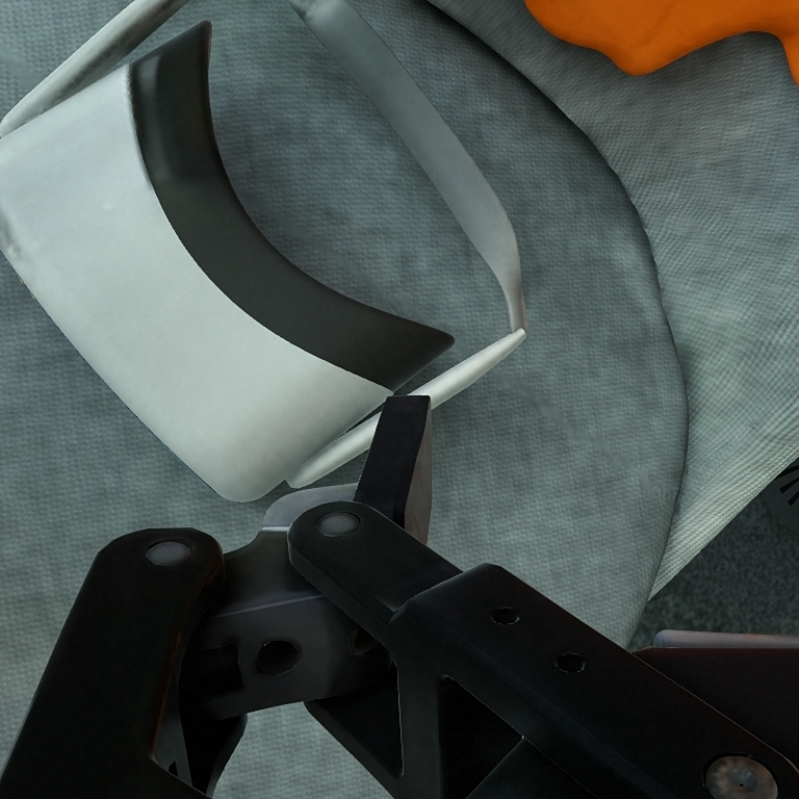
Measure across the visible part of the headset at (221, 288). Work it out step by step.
Real size ≈ 18.6 cm
Endpoints: (53, 71), (352, 458)
Size in the image = √((352 − 53)² + (458 − 71)²) = 489 px
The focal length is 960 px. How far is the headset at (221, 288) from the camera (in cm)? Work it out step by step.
Distance = focal length × real size / size in the image = 960 × 18.6 / 489 = 36.5 cm
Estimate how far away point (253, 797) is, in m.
0.433
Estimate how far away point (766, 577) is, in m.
1.084
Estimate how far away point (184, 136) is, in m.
0.356
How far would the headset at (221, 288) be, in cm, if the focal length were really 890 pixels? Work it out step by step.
Distance = focal length × real size / size in the image = 890 × 18.6 / 489 = 33.9 cm
